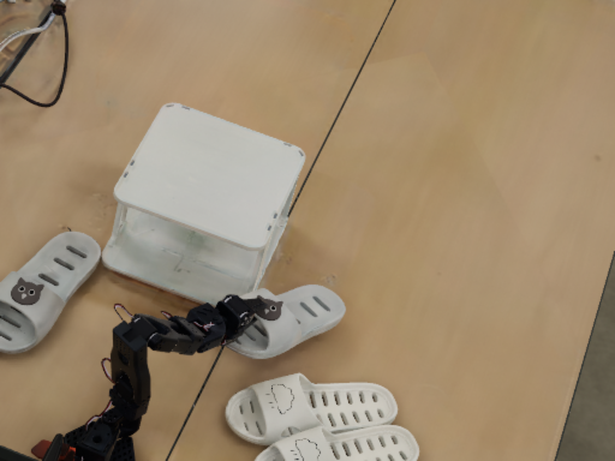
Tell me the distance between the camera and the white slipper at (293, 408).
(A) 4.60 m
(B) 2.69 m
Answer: B
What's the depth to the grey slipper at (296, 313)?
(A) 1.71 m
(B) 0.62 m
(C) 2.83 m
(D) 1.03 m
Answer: C
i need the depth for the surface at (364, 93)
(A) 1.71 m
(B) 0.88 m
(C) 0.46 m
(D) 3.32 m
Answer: D
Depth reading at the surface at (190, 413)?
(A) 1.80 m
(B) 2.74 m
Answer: B
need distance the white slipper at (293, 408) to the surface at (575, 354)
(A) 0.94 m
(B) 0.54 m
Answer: B
